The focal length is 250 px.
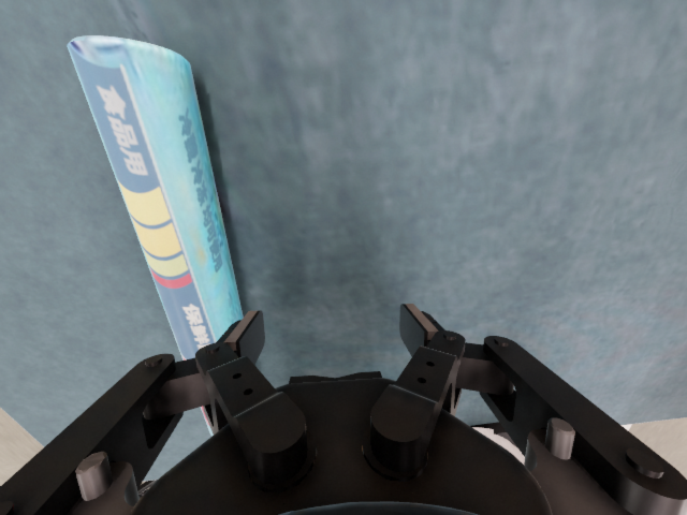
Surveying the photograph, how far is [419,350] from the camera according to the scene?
0.279 feet

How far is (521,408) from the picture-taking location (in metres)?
0.078

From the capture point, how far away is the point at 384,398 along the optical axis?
0.060m

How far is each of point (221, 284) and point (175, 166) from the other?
0.078 m

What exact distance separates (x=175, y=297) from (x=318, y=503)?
0.502 feet

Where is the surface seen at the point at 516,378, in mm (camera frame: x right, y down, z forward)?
(56, 39, 80)

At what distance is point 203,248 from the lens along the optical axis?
15.3cm

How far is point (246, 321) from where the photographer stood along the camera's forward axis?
12.5 cm

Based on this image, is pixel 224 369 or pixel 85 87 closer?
pixel 224 369

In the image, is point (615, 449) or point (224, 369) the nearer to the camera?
point (615, 449)

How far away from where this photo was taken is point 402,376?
72 mm

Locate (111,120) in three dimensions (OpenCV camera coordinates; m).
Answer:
(-0.110, -0.065, 0.116)

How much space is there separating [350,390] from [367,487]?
2.7 cm

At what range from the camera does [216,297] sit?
0.554 ft

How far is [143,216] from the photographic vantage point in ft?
0.445

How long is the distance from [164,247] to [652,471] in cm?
19.6
